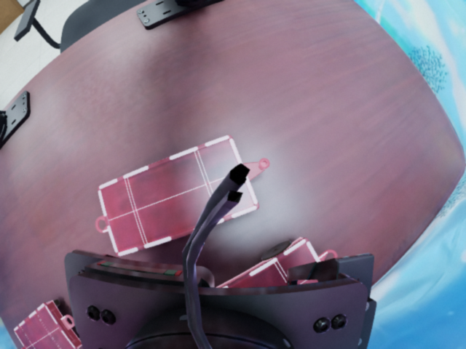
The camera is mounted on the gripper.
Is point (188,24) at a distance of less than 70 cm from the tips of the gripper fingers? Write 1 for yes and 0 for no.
1
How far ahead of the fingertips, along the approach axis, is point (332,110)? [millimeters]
86
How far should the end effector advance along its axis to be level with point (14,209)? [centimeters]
7.9
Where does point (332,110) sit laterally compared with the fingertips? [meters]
right: 0.139
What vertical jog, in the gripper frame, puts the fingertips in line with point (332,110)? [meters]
up: 0.182
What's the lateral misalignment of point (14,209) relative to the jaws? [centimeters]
left: 36.7
